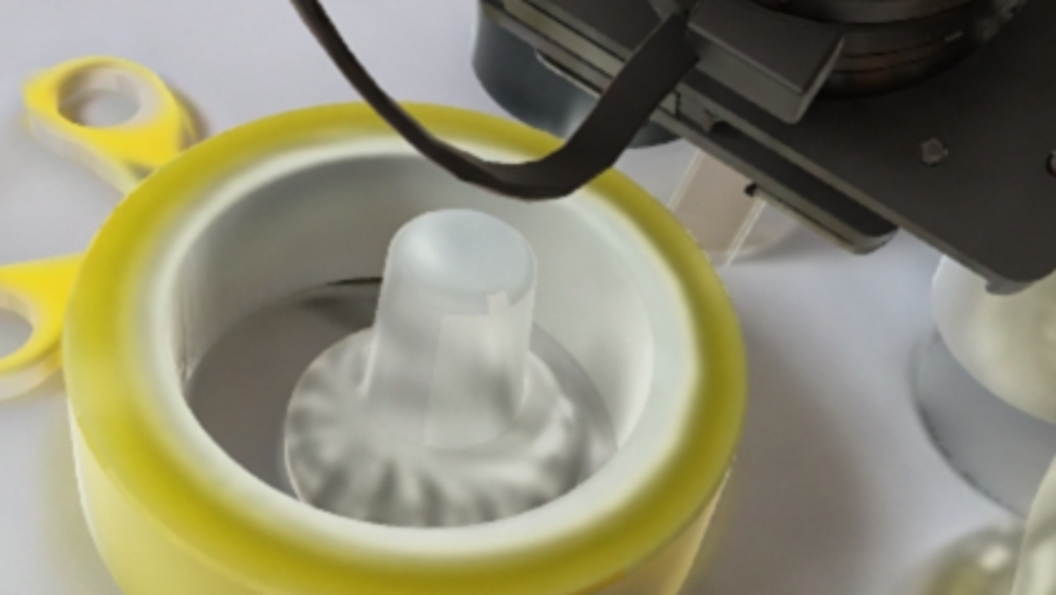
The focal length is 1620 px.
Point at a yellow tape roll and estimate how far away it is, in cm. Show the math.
Position in the image: (628, 260)
Edges: (63, 335), (715, 506)
Span in pixels = √((715 - 63)² + (506 - 335)²) = 674 px
True span ≈ 10.8 cm
Depth = focal length × true span / span in pixels = 1620 × 10.8 / 674 = 26.0 cm
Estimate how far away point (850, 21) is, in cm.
17.9
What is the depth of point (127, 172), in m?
0.330
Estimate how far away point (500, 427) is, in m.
0.270
